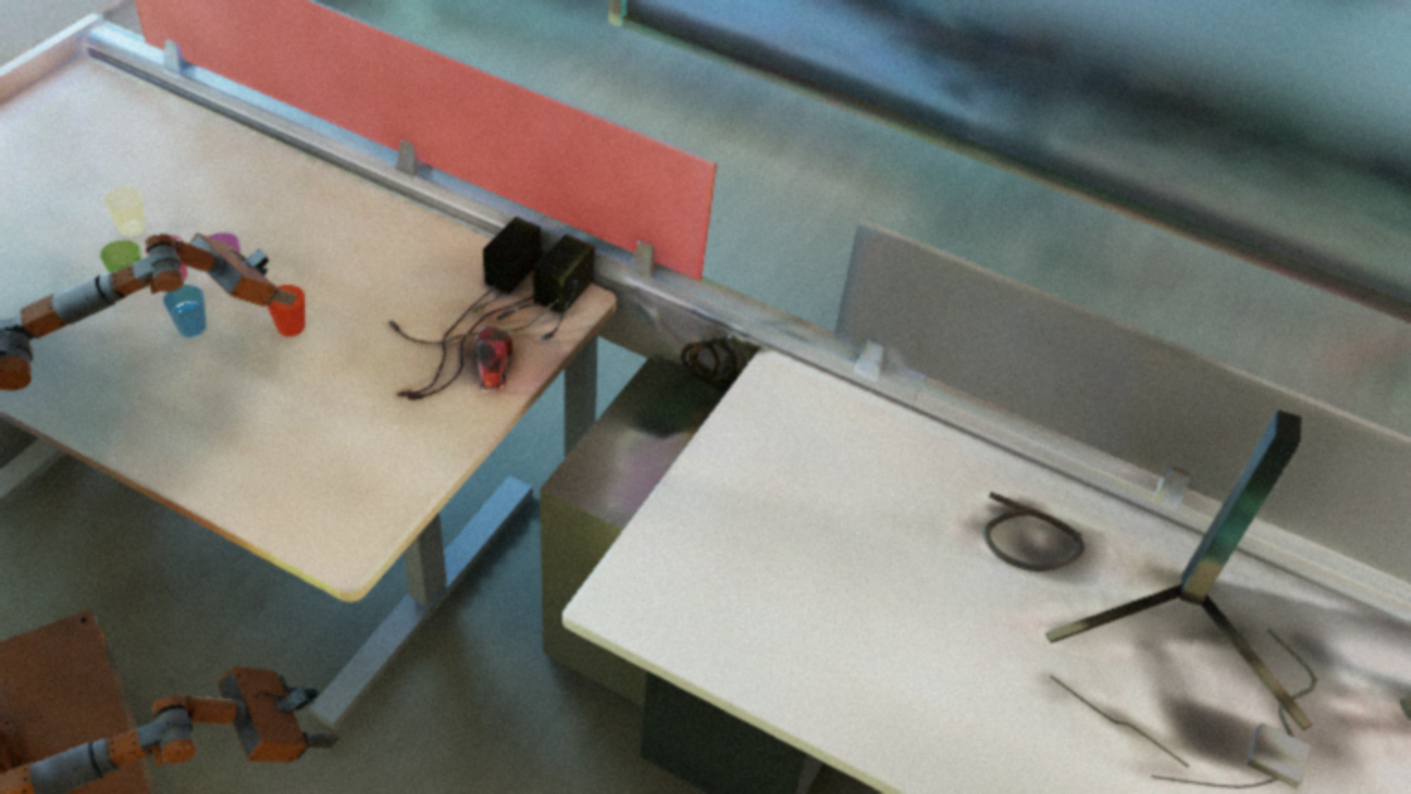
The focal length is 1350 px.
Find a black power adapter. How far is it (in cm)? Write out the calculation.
Pixel: (524, 252)
Opposite edges: (485, 283), (539, 228)
Size in the image = sqrt((539 - 485)^2 + (283 - 228)^2) = 77 px
Actual size: about 16.3 cm
Distance = focal length * actual size / size in the image = 1350 * 16.3 / 77 = 285.8 cm
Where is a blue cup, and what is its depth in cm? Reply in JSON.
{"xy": [182, 302], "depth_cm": 268.5}
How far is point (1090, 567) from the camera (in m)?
2.45
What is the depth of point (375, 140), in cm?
301.9
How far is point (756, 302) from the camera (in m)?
2.81
